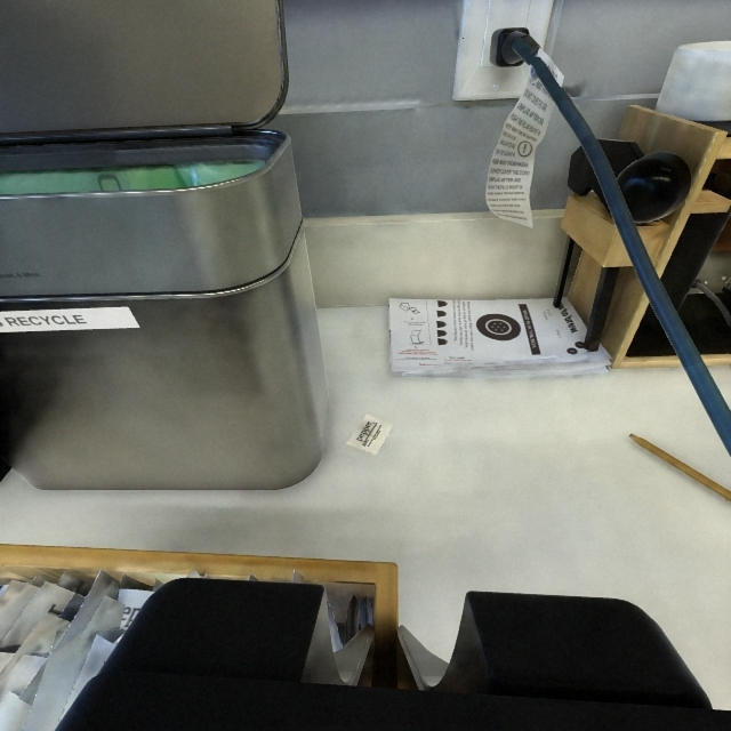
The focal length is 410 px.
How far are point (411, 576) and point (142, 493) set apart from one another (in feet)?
0.672

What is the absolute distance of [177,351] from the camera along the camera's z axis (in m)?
0.215

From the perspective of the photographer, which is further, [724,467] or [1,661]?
[724,467]

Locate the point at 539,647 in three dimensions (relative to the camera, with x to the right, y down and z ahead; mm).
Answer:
(17, 27, 39)

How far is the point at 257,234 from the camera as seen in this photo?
188 mm

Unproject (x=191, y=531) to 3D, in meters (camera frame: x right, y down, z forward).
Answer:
(-0.119, 0.114, 0.278)

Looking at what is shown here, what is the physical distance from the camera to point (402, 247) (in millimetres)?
439

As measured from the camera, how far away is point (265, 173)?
0.182m

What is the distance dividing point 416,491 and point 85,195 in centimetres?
25.5

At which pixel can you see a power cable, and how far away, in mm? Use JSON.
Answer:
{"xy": [690, 355], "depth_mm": 192}

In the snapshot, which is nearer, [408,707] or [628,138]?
[408,707]

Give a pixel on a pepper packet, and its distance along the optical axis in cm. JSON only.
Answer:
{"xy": [371, 431], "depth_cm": 33.7}

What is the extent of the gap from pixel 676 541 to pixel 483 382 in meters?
0.178

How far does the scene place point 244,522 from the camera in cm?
28.2

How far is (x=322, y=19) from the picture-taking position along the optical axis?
334mm

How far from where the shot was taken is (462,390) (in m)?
0.372

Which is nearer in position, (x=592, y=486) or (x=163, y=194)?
(x=163, y=194)

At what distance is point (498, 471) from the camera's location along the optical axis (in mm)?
305

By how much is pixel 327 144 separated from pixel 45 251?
0.289m
